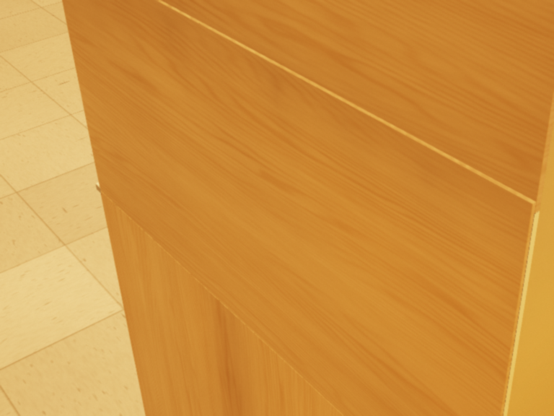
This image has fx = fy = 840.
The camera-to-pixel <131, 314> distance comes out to 43.8 inches.
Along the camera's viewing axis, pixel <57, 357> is 69.1 inches out.
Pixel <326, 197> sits 23.9 inches from the camera.
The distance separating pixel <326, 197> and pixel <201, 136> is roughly 6.8 inches.
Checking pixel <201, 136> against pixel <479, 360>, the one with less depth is pixel <479, 360>.
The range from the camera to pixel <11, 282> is 77.4 inches.
